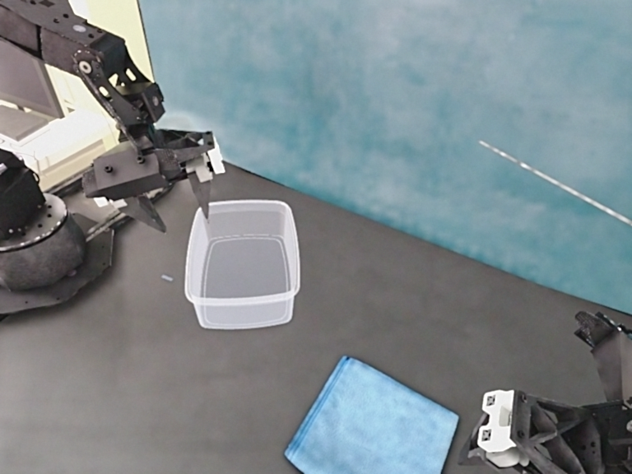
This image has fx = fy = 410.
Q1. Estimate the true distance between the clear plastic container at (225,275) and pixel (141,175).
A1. 30.0 cm.

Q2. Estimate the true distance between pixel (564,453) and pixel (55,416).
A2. 52.0 cm.

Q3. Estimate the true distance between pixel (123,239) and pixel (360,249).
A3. 40.5 cm.

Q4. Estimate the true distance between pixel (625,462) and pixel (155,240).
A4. 65.6 cm.

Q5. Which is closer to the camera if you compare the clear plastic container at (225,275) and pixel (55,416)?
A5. Pixel (55,416).

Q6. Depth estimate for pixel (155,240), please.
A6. 69.6 cm.

